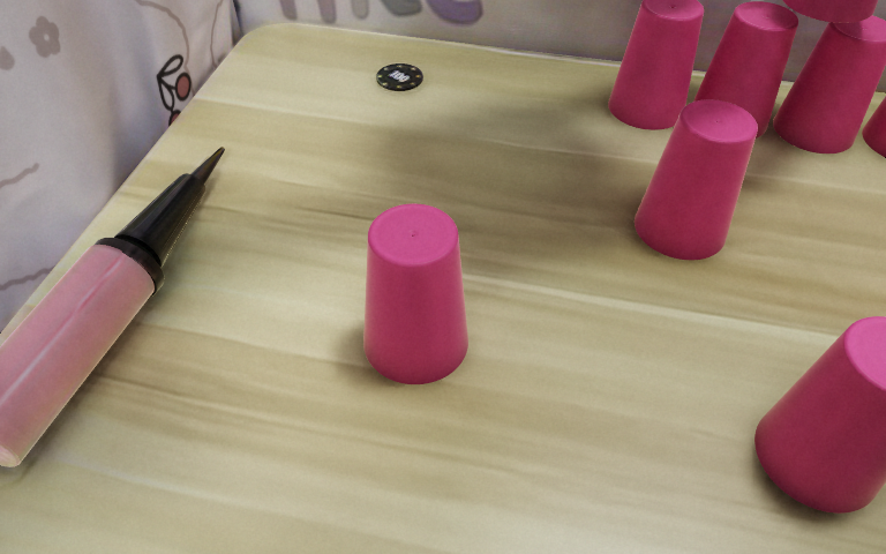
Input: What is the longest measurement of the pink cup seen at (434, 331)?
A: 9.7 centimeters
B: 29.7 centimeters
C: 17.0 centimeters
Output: A
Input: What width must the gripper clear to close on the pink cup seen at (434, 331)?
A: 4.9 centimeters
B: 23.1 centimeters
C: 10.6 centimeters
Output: A
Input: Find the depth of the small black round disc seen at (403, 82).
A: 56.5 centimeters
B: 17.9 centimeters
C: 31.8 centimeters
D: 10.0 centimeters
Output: A
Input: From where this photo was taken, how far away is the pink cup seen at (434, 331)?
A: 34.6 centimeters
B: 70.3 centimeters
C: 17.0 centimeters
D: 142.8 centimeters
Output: A
